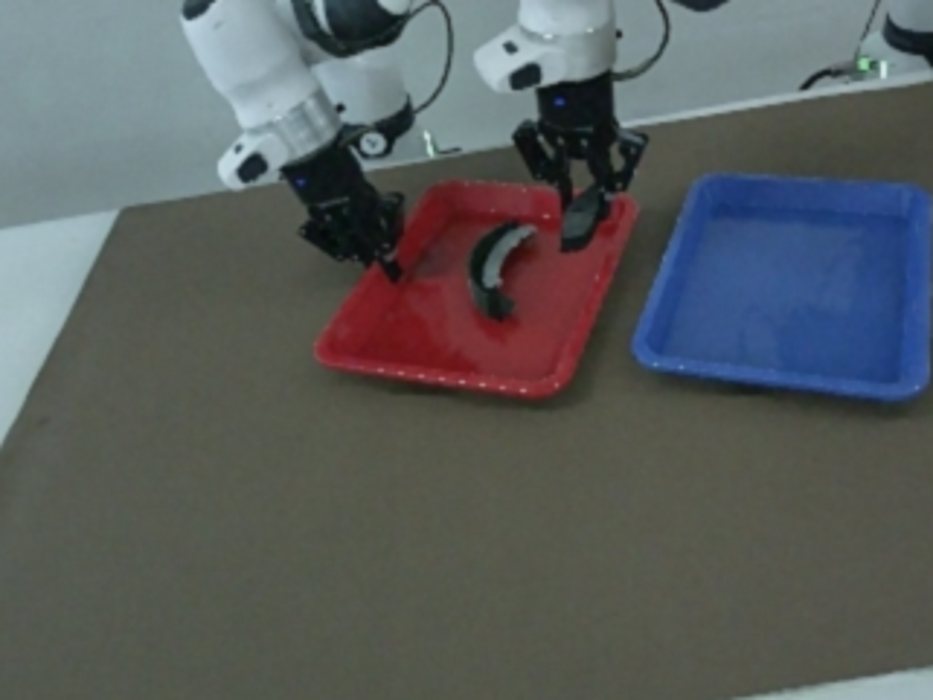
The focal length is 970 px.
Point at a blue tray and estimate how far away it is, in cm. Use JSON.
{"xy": [792, 283], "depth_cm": 99.1}
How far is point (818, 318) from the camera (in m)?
0.94
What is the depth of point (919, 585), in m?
0.69
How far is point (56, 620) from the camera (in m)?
0.76
